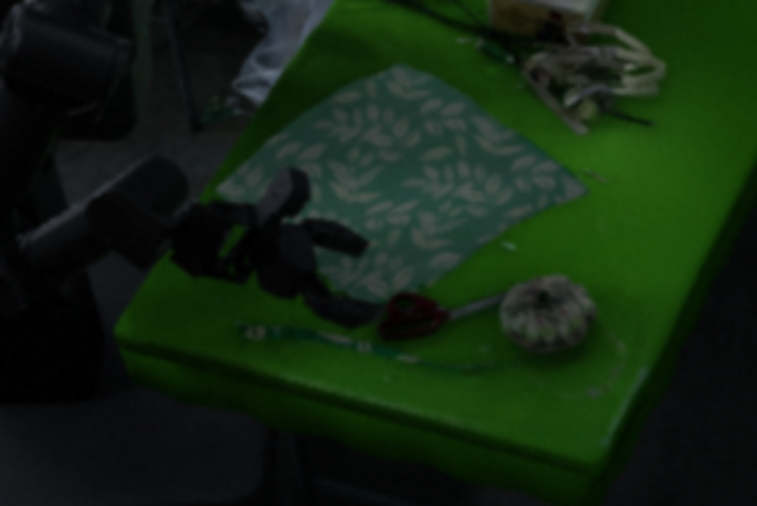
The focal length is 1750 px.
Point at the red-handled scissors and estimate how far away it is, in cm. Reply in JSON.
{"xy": [407, 319], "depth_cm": 237.6}
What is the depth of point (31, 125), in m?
2.12
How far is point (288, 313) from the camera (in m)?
2.40
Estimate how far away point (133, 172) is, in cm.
211.2
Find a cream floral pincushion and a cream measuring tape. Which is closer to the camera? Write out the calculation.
Cream floral pincushion: at (531, 313), depth ≈ 233.1 cm
Cream measuring tape: at (573, 56), depth ≈ 274.8 cm
Compare the depths: 233.1 < 274.8
Answer: cream floral pincushion
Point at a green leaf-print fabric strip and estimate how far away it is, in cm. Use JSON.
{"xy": [247, 330], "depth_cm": 236.8}
